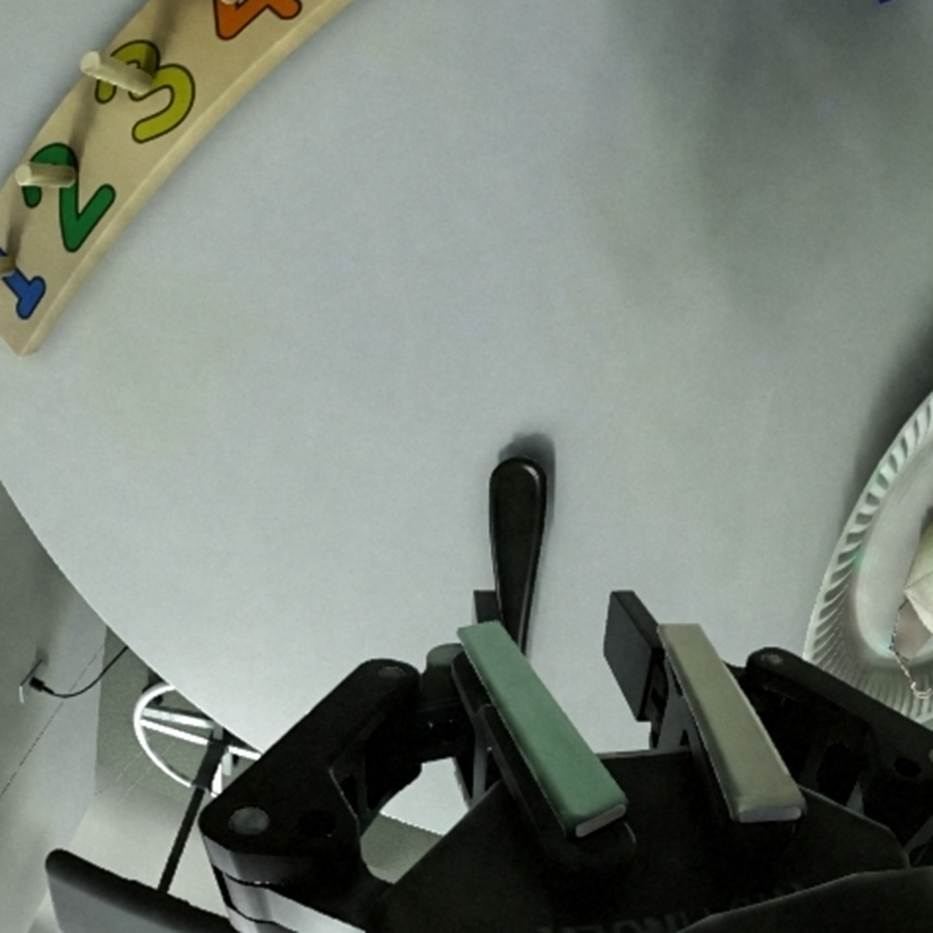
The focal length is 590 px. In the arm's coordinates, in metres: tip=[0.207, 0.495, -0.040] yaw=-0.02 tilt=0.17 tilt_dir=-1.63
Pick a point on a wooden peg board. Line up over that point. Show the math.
Wooden peg board: at (170, 46)
Going straight down, the gripper lands at: (530, 540)
Offset right in the picture ≈ -0.120 m
Offset up in the picture ≈ 0.176 m
Picture right, in the arm's axes = (cos(yaw), sin(yaw)) = (cos(-0.02), sin(-0.02)) = (1.000, -0.020)
Picture up, in the arm's axes = (-sin(yaw), cos(yaw)) = (0.020, 1.000)
Move = offset right × picture right + offset up × picture up = -0.120 × (1.000, -0.020) + 0.176 × (0.020, 1.000) = (-0.116, 0.178) m
Goal = tip + move = (0.207, 0.495) + (-0.116, 0.178) = (0.091, 0.673) m
Length of the move = √((-0.116)² + 0.178²) = 0.212 m
Already lined up (within 0.02 m)? 0.212 ≥ 0.02, so no
